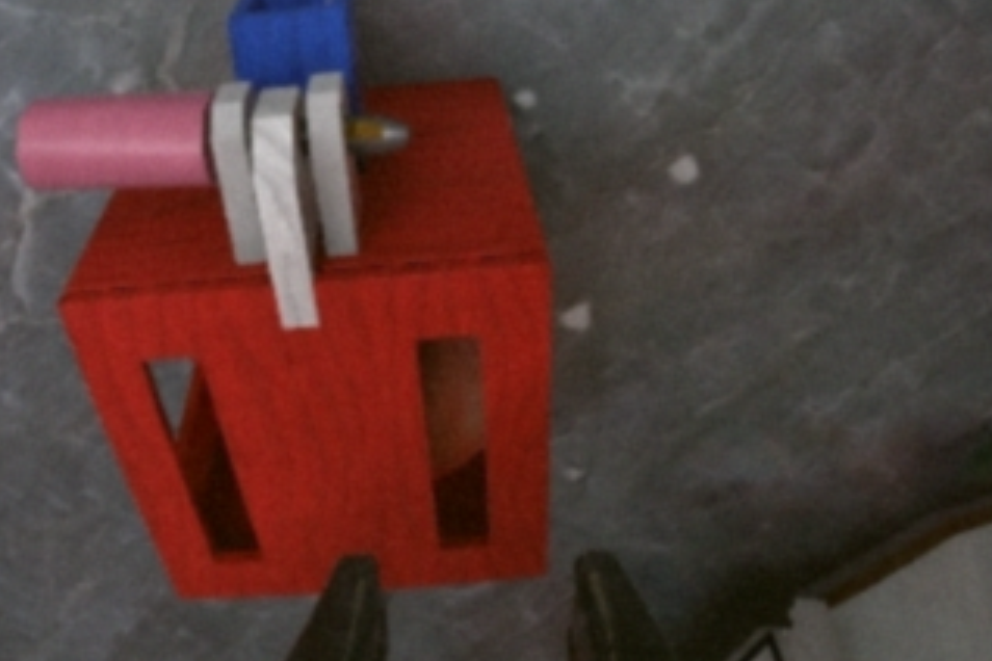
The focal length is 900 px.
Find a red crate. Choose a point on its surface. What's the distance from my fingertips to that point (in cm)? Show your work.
Where the fingertips would meet: pixel (477, 593), depth ≈ 10.1 cm
Red crate: pixel (260, 438), depth ≈ 14.6 cm
Forward = object depth - fingertip depth = 14.6 - 10.1 = 4.5 cm
Right of the fingertips ≈ -3.6 cm
Down from the fingertips ≈ -1.0 cm
Straight-line distance = √(forward² + right² + down²) = √(4.5² + (-3.6)² + (-1.0)²) = 5.8 cm
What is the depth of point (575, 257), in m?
0.222
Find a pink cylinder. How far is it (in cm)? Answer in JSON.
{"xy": [110, 135], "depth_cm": 12.5}
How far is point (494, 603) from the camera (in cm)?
30.0
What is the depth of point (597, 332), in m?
0.236
